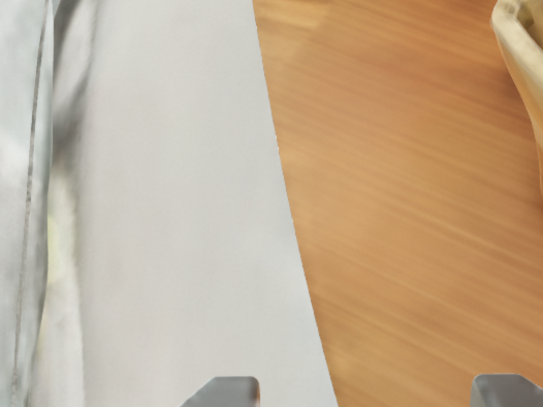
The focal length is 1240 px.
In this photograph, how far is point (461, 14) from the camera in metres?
0.462

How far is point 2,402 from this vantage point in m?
0.754

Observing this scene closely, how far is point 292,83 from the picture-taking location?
0.472 metres

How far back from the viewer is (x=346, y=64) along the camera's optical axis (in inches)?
18.43

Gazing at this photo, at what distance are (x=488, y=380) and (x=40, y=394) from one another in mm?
777

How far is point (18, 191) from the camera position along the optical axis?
0.850m

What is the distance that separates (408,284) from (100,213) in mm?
501

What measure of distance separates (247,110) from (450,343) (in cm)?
47.9

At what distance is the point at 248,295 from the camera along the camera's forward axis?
2.609 ft

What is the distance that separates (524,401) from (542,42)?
0.266m

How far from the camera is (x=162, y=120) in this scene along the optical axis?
905mm

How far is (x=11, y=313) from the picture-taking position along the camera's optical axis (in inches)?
31.44

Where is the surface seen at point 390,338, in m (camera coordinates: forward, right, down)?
(0.413, 0.040, 0.045)

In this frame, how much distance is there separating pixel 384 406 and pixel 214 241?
435 millimetres

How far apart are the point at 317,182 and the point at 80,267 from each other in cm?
45.9

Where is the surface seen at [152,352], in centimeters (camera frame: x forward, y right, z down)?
(81.4, -7.8, 9.8)

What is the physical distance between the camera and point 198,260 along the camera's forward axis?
0.829 m

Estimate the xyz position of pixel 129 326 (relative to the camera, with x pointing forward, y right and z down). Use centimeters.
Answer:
(83.3, -9.5, 8.3)
